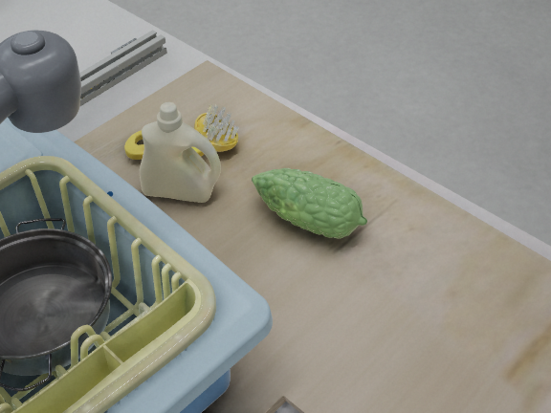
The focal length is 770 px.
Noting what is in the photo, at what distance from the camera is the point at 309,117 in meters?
0.705

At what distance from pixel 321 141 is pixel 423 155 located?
1.109 m

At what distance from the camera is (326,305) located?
550mm

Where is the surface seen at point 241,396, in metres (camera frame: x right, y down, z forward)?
(-0.022, 0.123, 0.502)

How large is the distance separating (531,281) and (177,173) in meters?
0.275

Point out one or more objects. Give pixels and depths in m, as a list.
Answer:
- yellow dish rack (112, 382): 0.404 m
- yellow brush (213, 131): 0.634 m
- cream detergent bottle (183, 174): 0.594 m
- grey faucet (27, 76): 0.276 m

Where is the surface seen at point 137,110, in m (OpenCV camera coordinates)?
(-0.124, -0.086, 0.695)

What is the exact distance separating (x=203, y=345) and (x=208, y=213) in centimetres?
19.7

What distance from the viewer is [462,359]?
1.704 ft

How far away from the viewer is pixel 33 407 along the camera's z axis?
0.402 meters

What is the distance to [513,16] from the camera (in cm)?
209.8

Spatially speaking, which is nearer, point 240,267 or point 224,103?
point 240,267

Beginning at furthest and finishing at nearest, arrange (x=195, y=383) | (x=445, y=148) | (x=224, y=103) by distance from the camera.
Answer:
(x=445, y=148) → (x=224, y=103) → (x=195, y=383)

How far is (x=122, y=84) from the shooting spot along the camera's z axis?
0.739m

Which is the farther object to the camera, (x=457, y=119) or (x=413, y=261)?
(x=457, y=119)

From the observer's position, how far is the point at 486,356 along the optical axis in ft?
1.710

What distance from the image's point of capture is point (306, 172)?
1.926 feet

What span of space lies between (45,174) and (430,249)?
28.5 cm
